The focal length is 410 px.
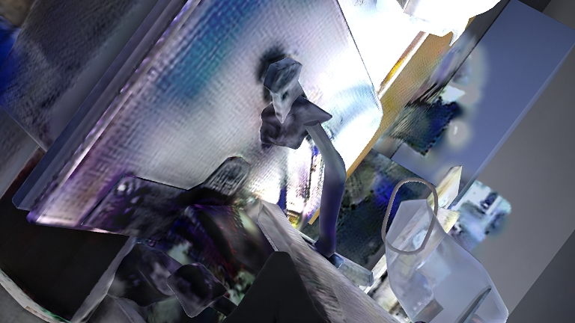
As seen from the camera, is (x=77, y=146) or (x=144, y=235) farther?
(x=144, y=235)

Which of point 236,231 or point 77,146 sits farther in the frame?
point 236,231

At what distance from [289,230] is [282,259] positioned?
0.105m

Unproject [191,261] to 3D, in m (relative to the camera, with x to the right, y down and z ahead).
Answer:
(-0.041, 0.042, 0.171)

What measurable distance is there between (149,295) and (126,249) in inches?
0.84

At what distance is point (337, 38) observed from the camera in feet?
0.637

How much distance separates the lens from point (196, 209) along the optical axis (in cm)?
17.8

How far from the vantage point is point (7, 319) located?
15.7cm

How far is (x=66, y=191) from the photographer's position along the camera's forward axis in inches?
5.00

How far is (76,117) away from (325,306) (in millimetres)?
102

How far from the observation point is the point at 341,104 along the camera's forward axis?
0.238 meters

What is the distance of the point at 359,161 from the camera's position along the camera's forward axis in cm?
158.5

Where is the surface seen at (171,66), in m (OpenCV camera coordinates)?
(-0.037, -0.031, 0.130)

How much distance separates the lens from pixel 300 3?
0.160 metres

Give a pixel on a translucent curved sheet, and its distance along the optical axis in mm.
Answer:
(447,277), 436 mm

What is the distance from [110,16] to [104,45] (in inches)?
0.46

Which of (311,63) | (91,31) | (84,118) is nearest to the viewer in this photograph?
(84,118)

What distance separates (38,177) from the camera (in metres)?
0.124
